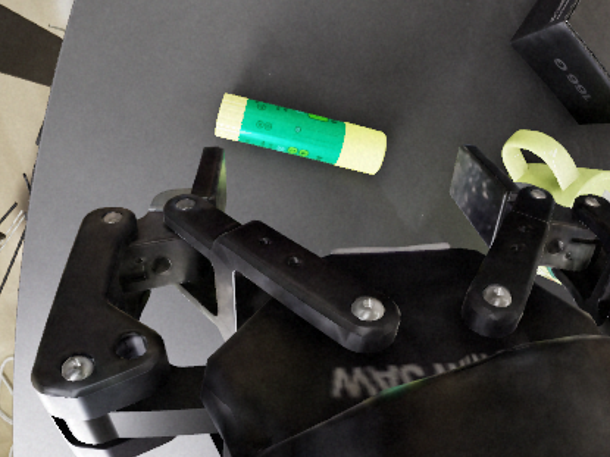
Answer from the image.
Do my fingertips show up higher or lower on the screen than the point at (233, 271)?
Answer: Higher.
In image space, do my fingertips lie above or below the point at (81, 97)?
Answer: Below.
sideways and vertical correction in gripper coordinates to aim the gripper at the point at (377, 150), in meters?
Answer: 0.049 meters to the right; 0.047 meters down.
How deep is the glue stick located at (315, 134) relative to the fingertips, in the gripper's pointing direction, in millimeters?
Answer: 116 millimeters.
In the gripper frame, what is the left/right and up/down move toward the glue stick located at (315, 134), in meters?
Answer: 0.008 meters to the right; 0.038 meters down.
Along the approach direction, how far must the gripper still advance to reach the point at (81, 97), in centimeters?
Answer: 15.5 centimeters.
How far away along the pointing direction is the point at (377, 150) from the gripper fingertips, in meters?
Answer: 0.111 meters.
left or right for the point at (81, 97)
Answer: Left.
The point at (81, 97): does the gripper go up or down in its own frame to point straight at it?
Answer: Down.
